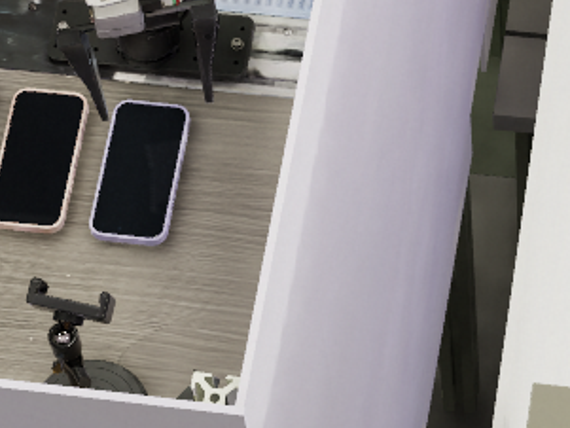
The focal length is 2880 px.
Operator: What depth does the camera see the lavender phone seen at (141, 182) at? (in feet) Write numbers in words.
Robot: Nine feet
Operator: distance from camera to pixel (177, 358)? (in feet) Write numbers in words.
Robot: Nine feet
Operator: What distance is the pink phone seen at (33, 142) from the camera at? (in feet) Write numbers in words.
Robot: Nine feet
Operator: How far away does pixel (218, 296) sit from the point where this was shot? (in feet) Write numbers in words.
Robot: Nine feet
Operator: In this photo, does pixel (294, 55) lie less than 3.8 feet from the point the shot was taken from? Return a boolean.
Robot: False
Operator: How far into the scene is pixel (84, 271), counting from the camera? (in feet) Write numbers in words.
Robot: Nine feet
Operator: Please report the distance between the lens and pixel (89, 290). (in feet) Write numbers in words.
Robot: Nine feet
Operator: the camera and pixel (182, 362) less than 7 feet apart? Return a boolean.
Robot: False
